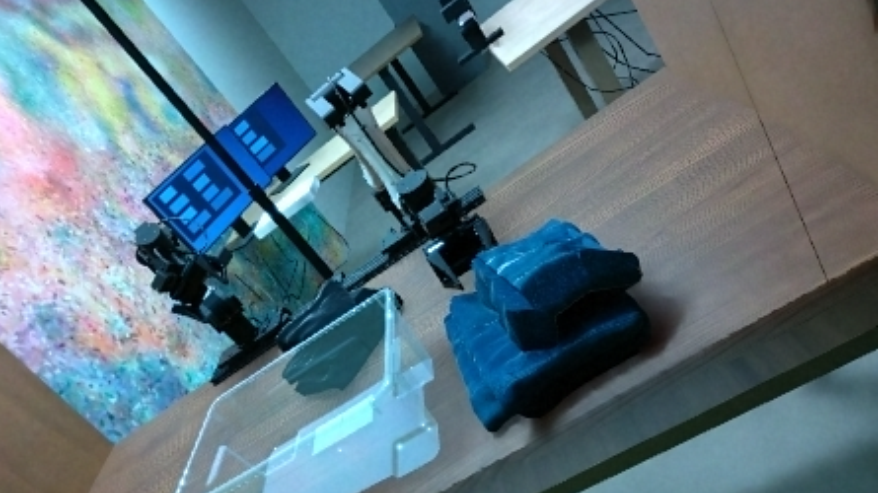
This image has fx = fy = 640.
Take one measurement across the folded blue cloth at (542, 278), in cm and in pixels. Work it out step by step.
True span ≈ 15.8 cm
Opposite edges: (497, 314), (595, 238)
Span in pixels = √((595 − 497)² + (314 − 238)²) = 124 px
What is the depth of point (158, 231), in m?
1.317
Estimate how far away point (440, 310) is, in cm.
112.8
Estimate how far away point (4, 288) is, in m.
1.793
